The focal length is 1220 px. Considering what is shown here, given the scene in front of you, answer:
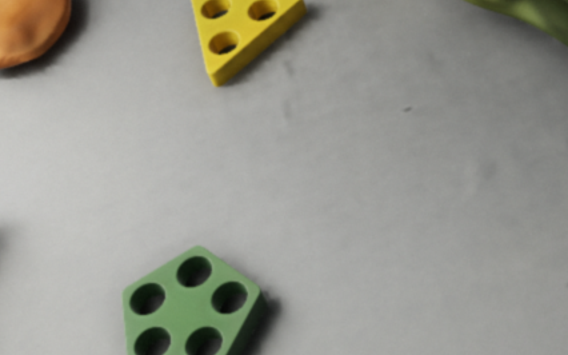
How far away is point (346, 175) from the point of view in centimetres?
44.9

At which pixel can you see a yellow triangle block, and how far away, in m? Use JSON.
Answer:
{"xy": [226, 67], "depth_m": 0.491}

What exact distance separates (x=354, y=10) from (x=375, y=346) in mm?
159

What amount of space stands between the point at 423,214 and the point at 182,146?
0.106m

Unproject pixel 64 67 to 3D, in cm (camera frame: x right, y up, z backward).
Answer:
(-9.2, 4.6, -52.9)

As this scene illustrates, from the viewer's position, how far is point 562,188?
41.7 cm

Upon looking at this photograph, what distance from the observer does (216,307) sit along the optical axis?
426 mm

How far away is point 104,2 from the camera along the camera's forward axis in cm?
54.8

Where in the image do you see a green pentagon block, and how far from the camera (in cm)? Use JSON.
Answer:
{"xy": [178, 311], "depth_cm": 42.3}

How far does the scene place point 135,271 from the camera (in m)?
0.451

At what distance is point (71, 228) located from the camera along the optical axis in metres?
0.472

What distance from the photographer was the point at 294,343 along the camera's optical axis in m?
0.412

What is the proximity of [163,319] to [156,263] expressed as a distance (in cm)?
3.2

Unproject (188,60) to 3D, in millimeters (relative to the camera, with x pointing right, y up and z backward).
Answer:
(-39, 48, -510)

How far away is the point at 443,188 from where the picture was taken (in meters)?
0.432
